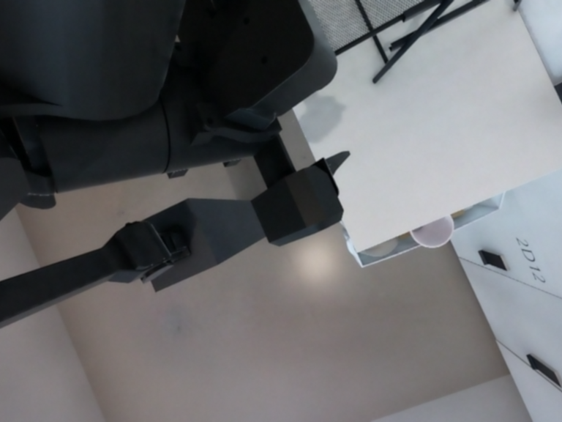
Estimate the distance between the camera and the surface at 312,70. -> Seen from the camera, the surface at 312,70 lies at a depth of 12.0 cm.
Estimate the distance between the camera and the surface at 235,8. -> Seen from the camera, the surface at 235,8 lies at a depth of 12.6 cm.
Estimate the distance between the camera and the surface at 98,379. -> Seen from the camera, the surface at 98,379 lies at a depth of 144.4 cm.
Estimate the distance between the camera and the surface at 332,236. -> Seen from the camera, the surface at 332,236 lies at a depth of 123.5 cm.
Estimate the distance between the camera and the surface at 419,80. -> Seen from the camera, the surface at 419,80 lies at a depth of 45.6 cm.
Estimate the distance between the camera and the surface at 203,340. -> Seen from the camera, the surface at 203,340 lies at a depth of 134.8 cm.
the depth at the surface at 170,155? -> The surface at 170,155 is at a depth of 13.9 cm.
